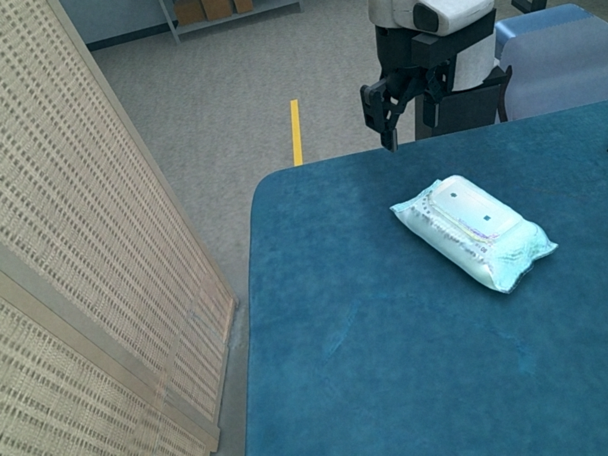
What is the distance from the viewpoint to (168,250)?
3.533 ft

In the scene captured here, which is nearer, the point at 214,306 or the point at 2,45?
the point at 2,45

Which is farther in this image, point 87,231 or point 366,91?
point 87,231

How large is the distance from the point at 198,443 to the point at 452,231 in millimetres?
966

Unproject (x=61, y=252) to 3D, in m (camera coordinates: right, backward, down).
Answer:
(-0.434, -0.704, 0.044)

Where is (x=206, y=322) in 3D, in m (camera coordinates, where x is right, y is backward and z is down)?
(-0.311, -1.253, 0.299)

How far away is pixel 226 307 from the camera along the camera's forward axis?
1.435 meters

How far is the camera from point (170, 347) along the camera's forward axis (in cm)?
102.3

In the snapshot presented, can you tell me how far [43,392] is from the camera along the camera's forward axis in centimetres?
63.3

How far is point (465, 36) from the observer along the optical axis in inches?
15.57

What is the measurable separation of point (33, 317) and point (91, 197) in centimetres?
26.8

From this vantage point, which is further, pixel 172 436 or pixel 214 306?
pixel 214 306

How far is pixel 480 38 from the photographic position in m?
0.409

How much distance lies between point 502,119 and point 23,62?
3.138 ft

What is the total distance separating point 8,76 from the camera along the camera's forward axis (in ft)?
2.108

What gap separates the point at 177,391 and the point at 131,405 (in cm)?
19.8

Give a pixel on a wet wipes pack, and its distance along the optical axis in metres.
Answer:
[504,250], 0.489 metres

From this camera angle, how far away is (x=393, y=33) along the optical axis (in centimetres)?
42.5
